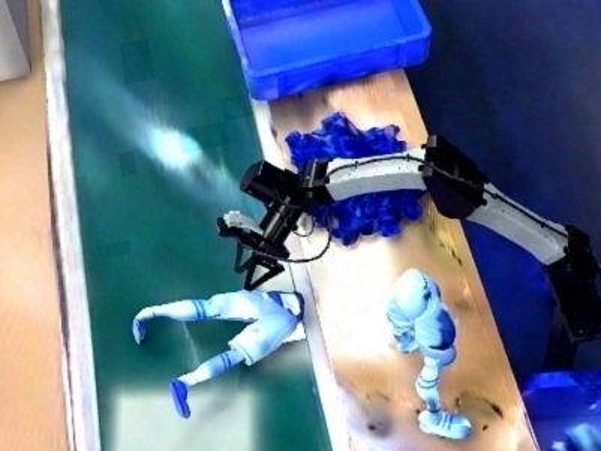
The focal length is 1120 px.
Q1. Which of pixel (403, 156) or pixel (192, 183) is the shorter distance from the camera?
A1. pixel (403, 156)

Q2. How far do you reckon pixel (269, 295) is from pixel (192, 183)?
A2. 0.4 m

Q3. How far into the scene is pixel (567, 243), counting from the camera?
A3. 2.0 m

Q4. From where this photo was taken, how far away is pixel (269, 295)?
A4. 2.1 m

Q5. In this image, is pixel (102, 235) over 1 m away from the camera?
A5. yes

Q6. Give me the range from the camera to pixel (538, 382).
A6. 2.3 m

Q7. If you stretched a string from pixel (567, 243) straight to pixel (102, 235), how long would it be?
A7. 0.9 m

